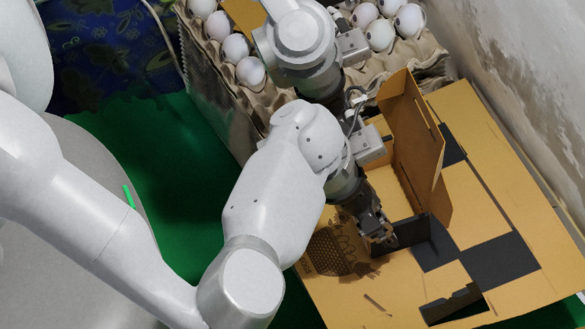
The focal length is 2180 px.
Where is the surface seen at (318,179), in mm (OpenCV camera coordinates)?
(32, 19, 2726)

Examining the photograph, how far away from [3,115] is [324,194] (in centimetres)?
47.5

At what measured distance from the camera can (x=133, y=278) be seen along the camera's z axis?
2.439m

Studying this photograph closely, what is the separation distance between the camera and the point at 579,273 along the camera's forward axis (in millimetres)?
2988

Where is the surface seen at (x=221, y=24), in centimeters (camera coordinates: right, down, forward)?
(-10.5, -20.6, 321.2)

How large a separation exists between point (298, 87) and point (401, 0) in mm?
401

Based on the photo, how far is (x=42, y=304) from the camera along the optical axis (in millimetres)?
2882

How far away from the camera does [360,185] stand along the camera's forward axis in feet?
9.315

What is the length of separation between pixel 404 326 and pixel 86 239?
66.9 centimetres

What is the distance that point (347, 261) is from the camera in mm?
3028

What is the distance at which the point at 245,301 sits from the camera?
7.979 ft

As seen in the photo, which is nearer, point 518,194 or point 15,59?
point 15,59

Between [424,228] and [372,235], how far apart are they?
11.3 cm

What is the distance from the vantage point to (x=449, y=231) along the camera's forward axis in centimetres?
304.3

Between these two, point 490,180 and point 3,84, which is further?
point 490,180

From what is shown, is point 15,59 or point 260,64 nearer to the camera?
point 15,59

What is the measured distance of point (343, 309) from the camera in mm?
2982
